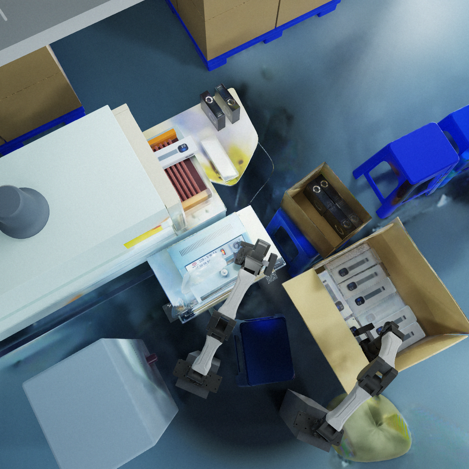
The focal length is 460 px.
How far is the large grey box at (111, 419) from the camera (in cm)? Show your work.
Real size ≈ 43.6 cm
Opposite edges: (80, 350), (130, 460)
Size in the image = √((130 − 80)² + (460 − 350)²) = 121 px
Distance from the camera = focal length × real size ÷ size in the image = 460 × 43.6 ÷ 121 = 165.8 cm
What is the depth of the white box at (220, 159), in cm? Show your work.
Real size ≈ 23.8 cm
Opposite edges: (206, 137), (232, 179)
Size in the image = √((232 − 206)² + (179 − 137)²) = 49 px
Distance from the camera = focal length × real size ÷ size in the image = 460 × 23.8 ÷ 49 = 223.4 cm
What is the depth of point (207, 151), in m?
2.208
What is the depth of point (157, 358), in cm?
237.8
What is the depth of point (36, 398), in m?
1.707
